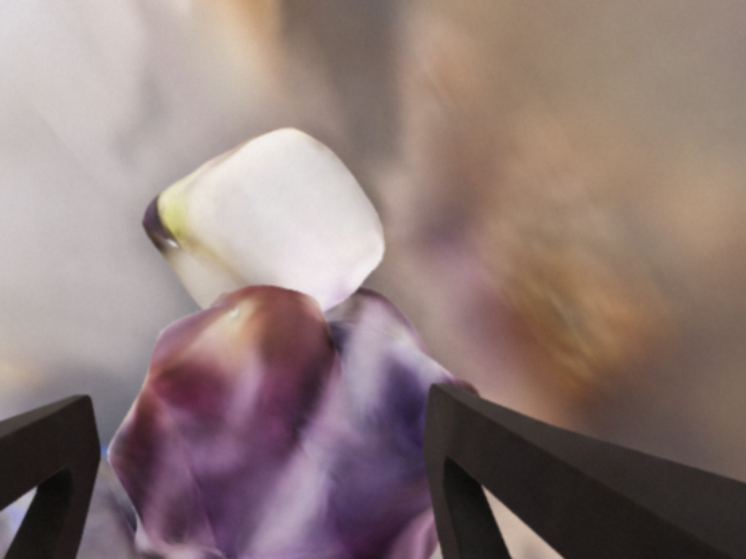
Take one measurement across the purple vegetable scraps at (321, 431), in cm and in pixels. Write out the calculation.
Physical size ~ 7.7 cm
Endpoints: (134, 543), (436, 363)
Size in the image = sqrt((436 - 134)**2 + (543 - 363)**2) = 352 px
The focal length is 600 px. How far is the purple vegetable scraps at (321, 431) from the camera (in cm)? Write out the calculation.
Distance = focal length * physical size / size in the image = 600 * 7.7 / 352 = 13.1 cm
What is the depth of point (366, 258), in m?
0.127
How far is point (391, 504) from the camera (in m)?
0.133
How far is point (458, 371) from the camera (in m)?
0.152
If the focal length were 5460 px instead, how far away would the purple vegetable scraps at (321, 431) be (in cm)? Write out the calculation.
Distance = focal length * physical size / size in the image = 5460 * 7.7 / 352 = 119.4 cm
